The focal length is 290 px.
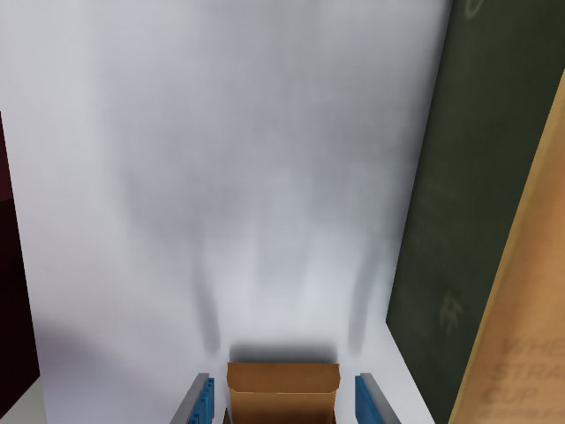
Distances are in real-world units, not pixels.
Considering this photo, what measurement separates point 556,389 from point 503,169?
0.268ft

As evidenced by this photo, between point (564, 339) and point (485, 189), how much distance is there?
5.5 cm

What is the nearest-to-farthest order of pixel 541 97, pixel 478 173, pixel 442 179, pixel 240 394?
1. pixel 541 97
2. pixel 478 173
3. pixel 442 179
4. pixel 240 394

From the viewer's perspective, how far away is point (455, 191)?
108 millimetres

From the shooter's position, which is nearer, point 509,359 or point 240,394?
point 509,359

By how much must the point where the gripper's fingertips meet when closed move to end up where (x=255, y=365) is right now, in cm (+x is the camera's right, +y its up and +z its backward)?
(-1.7, 0.9, -1.4)

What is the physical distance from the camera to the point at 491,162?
90mm

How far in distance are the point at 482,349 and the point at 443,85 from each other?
99 mm

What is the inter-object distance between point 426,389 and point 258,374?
0.284ft

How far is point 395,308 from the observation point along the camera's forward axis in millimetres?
156

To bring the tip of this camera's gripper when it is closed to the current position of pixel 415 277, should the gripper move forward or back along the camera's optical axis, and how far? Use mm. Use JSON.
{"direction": "back", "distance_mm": 21}

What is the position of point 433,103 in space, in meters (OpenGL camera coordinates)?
(0.065, 0.047, -0.127)

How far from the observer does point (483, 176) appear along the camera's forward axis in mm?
93

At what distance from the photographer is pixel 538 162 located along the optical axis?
75mm

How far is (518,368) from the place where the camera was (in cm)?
9.8

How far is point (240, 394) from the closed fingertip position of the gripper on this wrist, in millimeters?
41

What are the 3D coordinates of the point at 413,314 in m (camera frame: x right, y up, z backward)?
(0.060, -0.047, -0.135)

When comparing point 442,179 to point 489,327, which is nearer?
point 489,327

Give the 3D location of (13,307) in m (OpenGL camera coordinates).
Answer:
(-0.228, -0.081, -0.249)

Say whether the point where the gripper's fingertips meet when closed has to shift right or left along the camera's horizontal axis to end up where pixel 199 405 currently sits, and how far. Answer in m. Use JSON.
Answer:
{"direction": "left", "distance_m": 0.038}

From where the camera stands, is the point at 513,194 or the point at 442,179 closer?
the point at 513,194

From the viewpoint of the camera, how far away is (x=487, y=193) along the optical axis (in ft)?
0.298

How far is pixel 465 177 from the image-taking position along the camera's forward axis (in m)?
0.102

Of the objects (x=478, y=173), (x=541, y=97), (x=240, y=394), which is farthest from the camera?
(x=240, y=394)

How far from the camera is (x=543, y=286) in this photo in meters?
0.087

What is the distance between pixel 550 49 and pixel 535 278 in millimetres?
61
